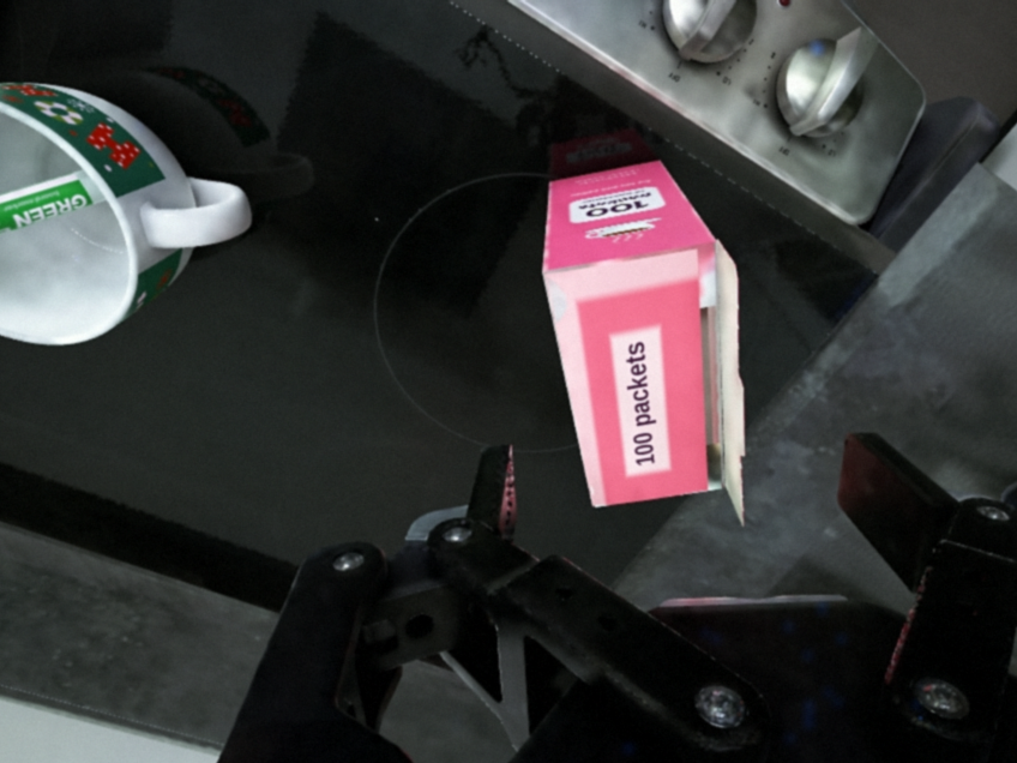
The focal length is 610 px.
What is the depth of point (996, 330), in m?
0.425
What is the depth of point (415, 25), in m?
0.326
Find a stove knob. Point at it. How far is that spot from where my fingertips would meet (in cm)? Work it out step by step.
Where the fingertips would meet: pixel (668, 451), depth ≈ 17.3 cm
Stove knob: pixel (824, 70), depth ≈ 33.9 cm
Forward = object depth - fingertip depth = 33.9 - 17.3 = 16.6 cm
Right of the fingertips ≈ 11.5 cm
Down from the fingertips ≈ -19.3 cm
Straight-line distance = sqrt(forward^2 + right^2 + down^2) = sqrt(16.6^2 + 11.5^2 + (-19.3)^2) = 27.9 cm
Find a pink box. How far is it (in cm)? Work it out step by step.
Pixel: (642, 298)
Edge pixels: (563, 370), (738, 335)
Size in pixels = sqrt((738 - 563)^2 + (370 - 335)^2) = 178 px
True size ≈ 7.4 cm
Depth = focal length * true size / size in pixels = 610 * 7.4 / 178 = 25.4 cm
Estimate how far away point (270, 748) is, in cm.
7.3
